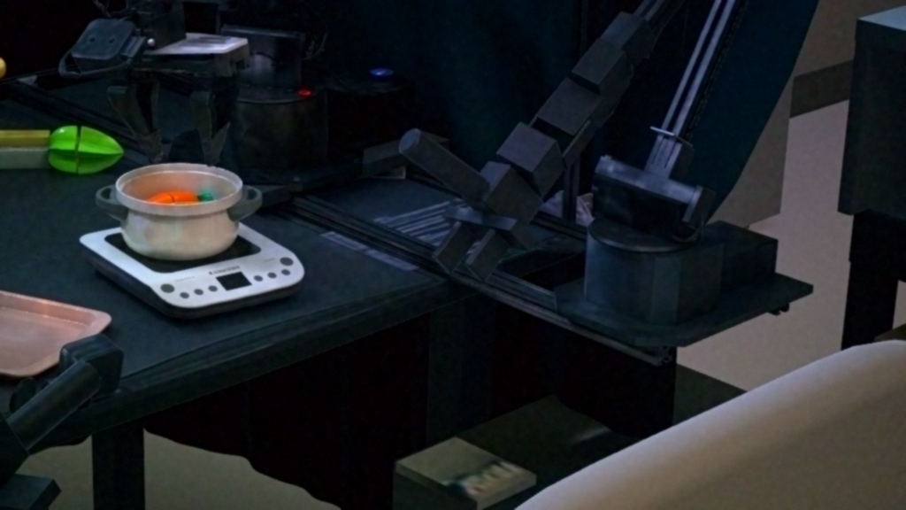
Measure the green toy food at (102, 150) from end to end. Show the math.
Real span ≈ 5.2 cm
Edge pixels: (77, 150), (123, 150)
Apparent span = 123 - 77 = 46 px
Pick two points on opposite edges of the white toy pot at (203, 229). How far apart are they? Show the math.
Real span ≈ 13.8 cm
Edge pixels: (103, 211), (255, 211)
Apparent span = 255 - 103 = 152 px
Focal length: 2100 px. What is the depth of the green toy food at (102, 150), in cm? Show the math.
Distance = focal length * real span / apparent span = 2100 * 5.2 / 46 = 237.4 cm
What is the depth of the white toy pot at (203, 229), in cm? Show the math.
Distance = focal length * real span / apparent span = 2100 * 13.8 / 152 = 190.7 cm
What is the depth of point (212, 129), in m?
1.875
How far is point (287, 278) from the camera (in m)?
1.918
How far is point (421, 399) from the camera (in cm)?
244.8
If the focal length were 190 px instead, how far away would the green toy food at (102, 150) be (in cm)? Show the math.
Distance = focal length * real span / apparent span = 190 * 5.2 / 46 = 21.5 cm
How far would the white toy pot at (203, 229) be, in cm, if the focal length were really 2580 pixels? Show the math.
Distance = focal length * real span / apparent span = 2580 * 13.8 / 152 = 234.2 cm
